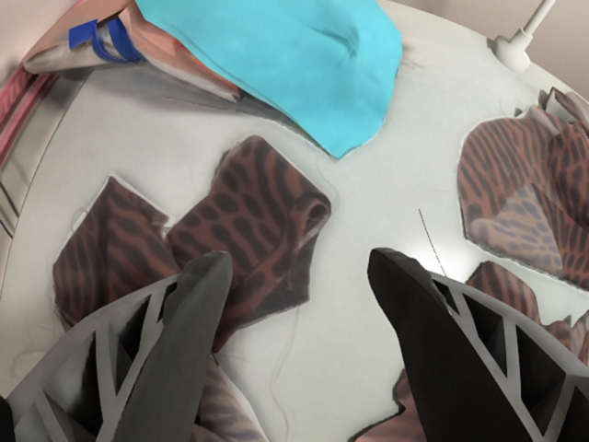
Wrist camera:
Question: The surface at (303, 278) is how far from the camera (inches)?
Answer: Somewhere near 5.0 in.

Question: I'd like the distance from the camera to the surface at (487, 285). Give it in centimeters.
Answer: Maybe 12.2 cm.

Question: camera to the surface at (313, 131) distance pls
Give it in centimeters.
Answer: Approximately 14.8 cm.

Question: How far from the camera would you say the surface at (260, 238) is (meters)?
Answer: 0.132 m, roughly.

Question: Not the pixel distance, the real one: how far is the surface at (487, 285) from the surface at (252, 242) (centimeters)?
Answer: Close to 12.9 cm.

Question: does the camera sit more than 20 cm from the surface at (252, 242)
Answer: nope

